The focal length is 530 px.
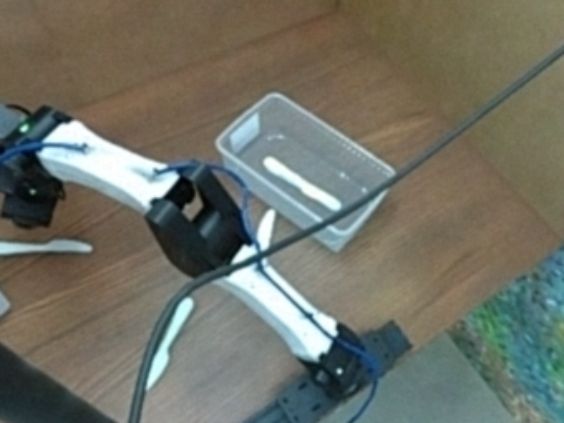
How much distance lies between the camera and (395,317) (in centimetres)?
94.8

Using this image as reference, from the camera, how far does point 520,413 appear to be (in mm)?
1527

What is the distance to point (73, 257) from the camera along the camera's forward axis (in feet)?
3.277

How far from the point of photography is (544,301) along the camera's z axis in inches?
46.85

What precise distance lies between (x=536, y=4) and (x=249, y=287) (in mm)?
663

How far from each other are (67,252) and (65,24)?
1.358ft

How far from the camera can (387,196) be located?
1.079 metres

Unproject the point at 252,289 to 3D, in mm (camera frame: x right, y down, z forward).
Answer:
(-29, 99, 680)

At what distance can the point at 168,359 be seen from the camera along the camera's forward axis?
909 mm

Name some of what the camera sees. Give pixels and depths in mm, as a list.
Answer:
- black cable (161, 320): 294 mm

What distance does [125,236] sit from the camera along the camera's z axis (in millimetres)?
1022

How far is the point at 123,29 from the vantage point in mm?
1083

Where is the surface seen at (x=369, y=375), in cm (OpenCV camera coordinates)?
(15.3, 27.1, 86.4)
